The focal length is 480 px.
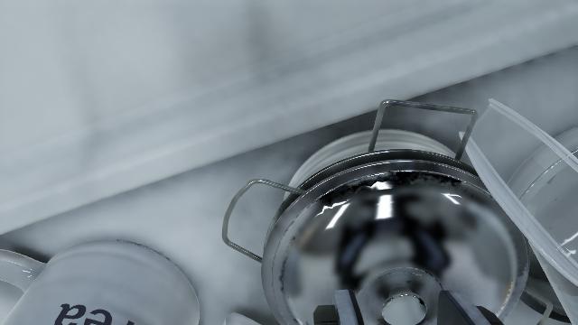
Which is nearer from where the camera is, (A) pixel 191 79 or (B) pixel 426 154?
(B) pixel 426 154

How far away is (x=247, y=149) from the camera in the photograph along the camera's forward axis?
171 mm

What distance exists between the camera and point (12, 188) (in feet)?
0.632

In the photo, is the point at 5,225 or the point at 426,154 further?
the point at 5,225

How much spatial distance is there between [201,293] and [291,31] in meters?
0.139

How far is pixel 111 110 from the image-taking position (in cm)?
19.0

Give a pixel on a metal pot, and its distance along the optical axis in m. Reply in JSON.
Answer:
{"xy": [400, 166], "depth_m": 0.156}

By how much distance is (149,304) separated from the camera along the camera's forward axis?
202 mm

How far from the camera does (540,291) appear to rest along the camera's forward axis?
21.8 centimetres

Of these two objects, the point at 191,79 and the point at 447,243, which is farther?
the point at 191,79

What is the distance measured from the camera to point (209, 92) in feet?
0.602

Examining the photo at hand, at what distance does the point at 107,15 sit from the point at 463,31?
0.410ft

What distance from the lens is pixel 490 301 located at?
0.561 feet

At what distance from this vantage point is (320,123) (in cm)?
16.4

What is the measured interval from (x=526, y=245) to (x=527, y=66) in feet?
0.223

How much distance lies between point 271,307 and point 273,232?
0.035 m

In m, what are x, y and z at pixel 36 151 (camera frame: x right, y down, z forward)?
(-0.105, -0.005, 0.198)

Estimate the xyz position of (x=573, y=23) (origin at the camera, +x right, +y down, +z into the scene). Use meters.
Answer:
(0.086, -0.042, 0.145)
